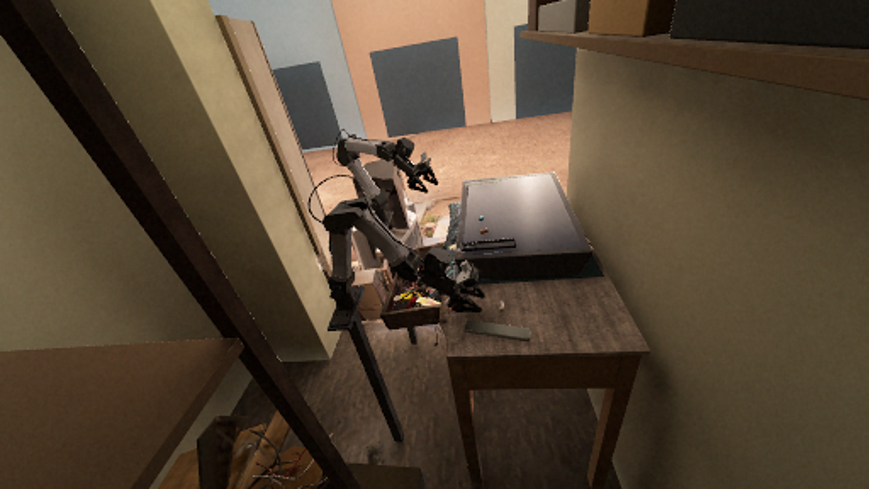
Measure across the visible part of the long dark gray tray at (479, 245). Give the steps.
Actual size ~ 20.3 cm
Opposite edges: (460, 247), (515, 242)
Size in pixels = sqrt((515 - 460)**2 + (247 - 242)**2) = 55 px
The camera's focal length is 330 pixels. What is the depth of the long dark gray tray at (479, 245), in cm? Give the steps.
Distance from the camera = focal length * actual size / size in pixels = 330 * 20.3 / 55 = 121.8 cm
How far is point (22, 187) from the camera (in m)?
1.15
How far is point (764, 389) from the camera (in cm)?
60.3
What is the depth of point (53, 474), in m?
0.34
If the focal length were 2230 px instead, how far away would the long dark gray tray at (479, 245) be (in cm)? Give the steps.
Distance from the camera = focal length * actual size / size in pixels = 2230 * 20.3 / 55 = 823.1 cm
